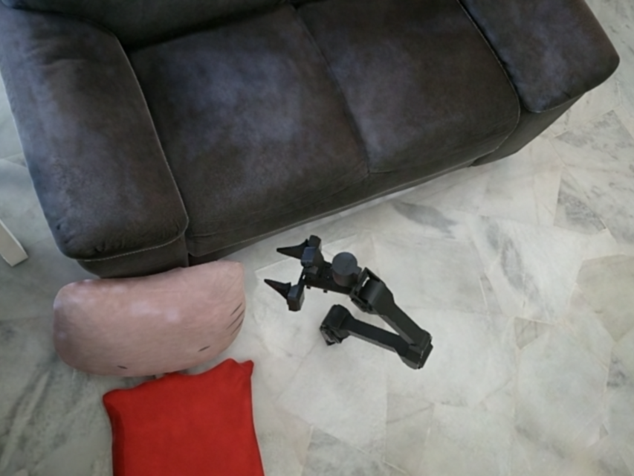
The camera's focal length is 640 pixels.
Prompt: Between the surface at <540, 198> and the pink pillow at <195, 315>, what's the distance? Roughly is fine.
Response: It's about 1.2m.

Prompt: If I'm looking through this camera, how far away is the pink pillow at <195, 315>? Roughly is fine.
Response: That's 1.6m.

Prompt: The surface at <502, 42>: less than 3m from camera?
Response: Yes

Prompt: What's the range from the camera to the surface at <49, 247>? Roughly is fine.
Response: 1.8m, roughly.

